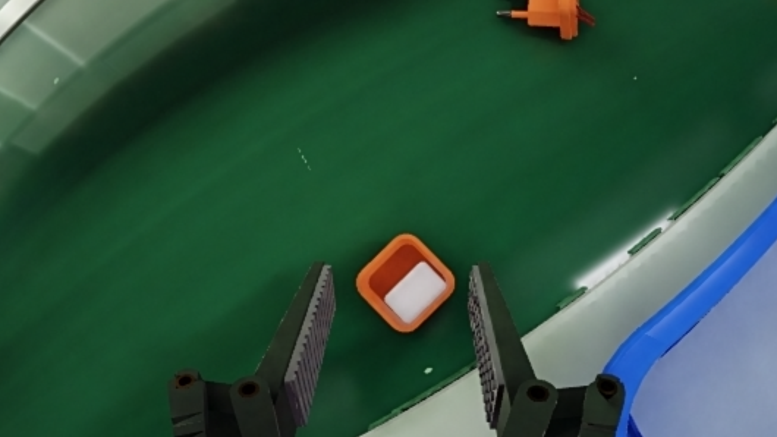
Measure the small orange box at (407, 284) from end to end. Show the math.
True span ≈ 3.2 cm
Opposite edges: (377, 255), (433, 310)
Apparent span = √((433 - 377)² + (310 - 255)²) = 78 px
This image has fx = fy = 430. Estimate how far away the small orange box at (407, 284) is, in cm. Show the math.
Distance from the camera = focal length × true span / apparent span = 430 × 3.2 / 78 = 17.6 cm
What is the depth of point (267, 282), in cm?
21.0
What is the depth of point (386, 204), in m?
0.216
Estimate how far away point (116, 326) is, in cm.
20.6
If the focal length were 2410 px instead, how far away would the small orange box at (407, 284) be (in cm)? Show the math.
Distance from the camera = focal length × true span / apparent span = 2410 × 3.2 / 78 = 98.9 cm
